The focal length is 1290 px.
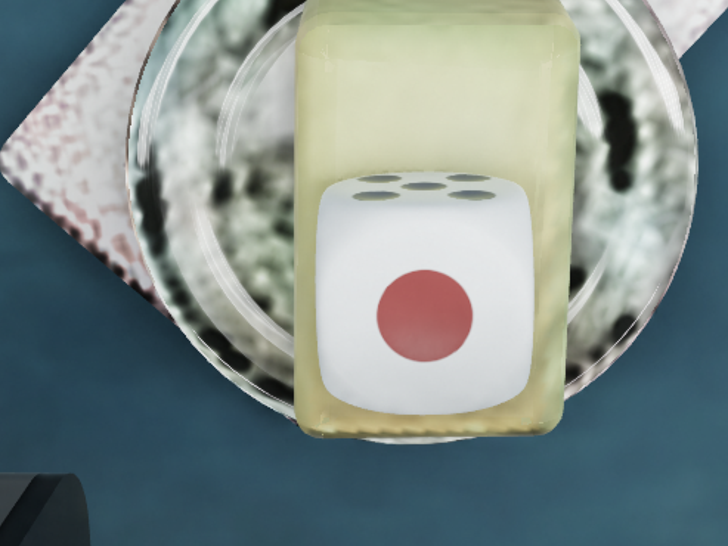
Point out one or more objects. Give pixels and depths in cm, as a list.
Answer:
- white die (405, 338): 10.2 cm

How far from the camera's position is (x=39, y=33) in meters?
0.169

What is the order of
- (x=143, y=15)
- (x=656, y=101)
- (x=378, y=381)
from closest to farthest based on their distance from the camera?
(x=378, y=381) → (x=656, y=101) → (x=143, y=15)

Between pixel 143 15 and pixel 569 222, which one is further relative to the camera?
pixel 143 15

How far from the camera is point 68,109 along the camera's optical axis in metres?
0.166

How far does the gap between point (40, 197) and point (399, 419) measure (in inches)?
2.76

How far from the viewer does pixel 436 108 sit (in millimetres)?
115

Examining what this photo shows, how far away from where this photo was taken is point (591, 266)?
0.444 feet

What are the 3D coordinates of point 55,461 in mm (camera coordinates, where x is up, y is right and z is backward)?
(-26, -43, -183)

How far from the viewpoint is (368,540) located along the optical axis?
184mm

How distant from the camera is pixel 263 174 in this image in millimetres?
134

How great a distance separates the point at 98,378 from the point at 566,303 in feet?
0.268

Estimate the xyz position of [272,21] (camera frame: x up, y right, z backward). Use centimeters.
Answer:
(2.5, -0.9, -13.1)

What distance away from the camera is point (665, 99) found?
0.131 meters

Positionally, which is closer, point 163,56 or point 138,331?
point 163,56

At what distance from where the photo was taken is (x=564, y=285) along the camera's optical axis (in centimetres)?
12.0

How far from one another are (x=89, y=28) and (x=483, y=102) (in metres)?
0.072
